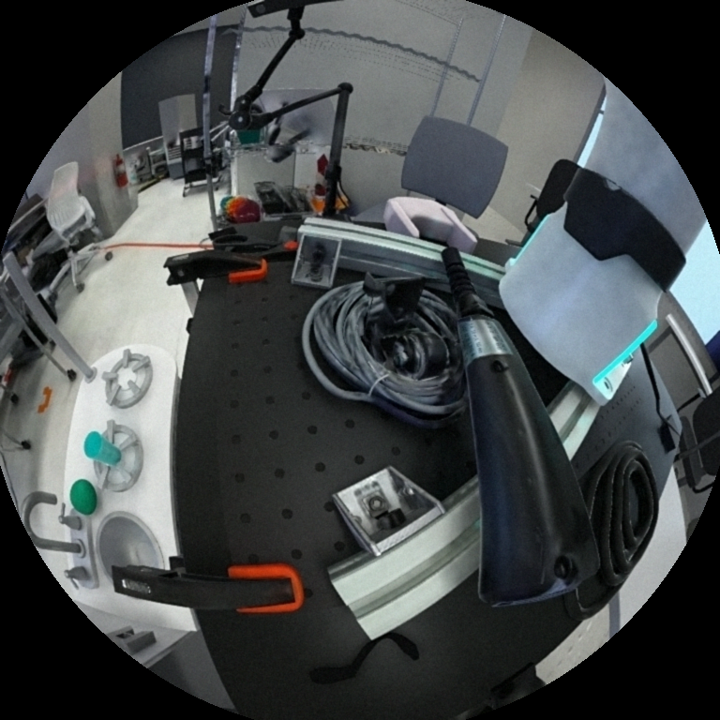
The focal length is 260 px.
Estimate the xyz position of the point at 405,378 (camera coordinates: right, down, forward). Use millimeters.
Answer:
(30, 12, 167)

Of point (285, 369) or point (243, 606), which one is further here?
point (285, 369)

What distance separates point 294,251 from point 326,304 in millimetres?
117

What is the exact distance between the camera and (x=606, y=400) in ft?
0.48

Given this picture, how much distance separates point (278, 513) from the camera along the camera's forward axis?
0.13 metres

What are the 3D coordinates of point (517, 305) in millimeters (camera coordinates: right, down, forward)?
(129, -45, 182)

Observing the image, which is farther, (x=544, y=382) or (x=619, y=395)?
(x=619, y=395)

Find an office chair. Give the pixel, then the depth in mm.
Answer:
(465, 151), 820 mm

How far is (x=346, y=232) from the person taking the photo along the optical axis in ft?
0.79

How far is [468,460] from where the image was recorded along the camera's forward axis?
166mm

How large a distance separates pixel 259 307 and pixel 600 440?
394 mm

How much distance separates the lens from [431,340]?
0.17m

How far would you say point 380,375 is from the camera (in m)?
0.17

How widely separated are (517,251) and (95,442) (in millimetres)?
916

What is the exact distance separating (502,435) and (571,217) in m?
0.17

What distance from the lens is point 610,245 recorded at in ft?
0.32

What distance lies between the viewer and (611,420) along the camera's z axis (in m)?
0.22

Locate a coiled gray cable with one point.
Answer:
[382, 384]

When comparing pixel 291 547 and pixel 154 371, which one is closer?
pixel 291 547
